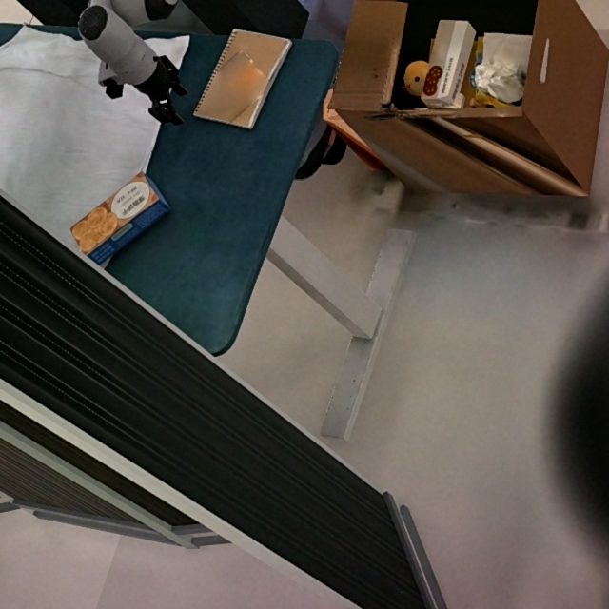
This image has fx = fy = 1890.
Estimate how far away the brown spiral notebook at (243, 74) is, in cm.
420.9
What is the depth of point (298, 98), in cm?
388.1
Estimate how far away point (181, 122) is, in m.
3.945
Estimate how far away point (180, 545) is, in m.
4.454
